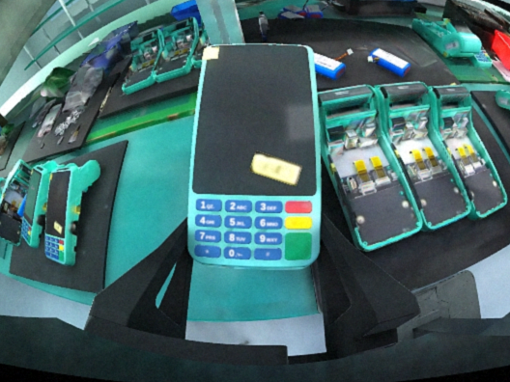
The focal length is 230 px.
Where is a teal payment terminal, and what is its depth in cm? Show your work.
Position in the image: (267, 215)
Endpoints: (191, 156), (320, 156)
Size in pixels = 320 - 191 = 129 px
Real size: about 7.3 cm
Depth = focal length * real size / size in pixels = 230 * 7.3 / 129 = 13.0 cm
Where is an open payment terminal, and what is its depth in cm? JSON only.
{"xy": [369, 177], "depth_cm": 22.4}
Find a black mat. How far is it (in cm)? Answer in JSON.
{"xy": [50, 147], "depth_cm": 38.2}
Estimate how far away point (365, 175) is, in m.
0.226
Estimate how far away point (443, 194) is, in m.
0.192
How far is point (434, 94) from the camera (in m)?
0.210
